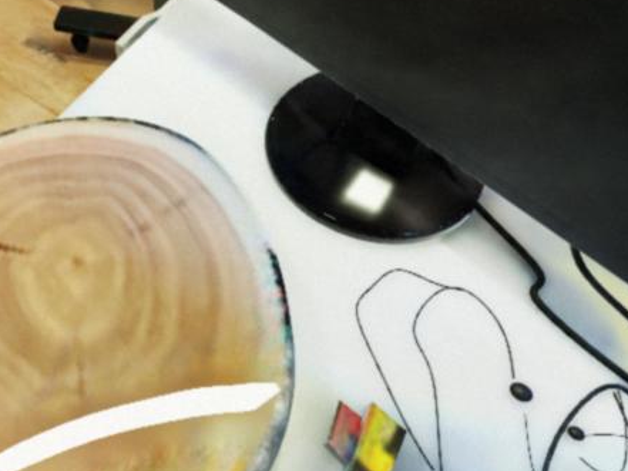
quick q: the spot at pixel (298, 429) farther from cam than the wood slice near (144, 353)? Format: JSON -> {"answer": true}
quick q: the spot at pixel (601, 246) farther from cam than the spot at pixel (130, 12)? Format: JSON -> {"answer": false}
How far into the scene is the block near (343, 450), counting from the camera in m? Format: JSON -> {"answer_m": 0.459}
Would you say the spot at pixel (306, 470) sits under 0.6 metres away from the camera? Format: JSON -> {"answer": true}
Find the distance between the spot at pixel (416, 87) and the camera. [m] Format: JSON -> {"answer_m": 0.453}
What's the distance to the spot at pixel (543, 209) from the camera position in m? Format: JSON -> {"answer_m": 0.466}
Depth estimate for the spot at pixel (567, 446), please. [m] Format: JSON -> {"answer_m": 0.516}
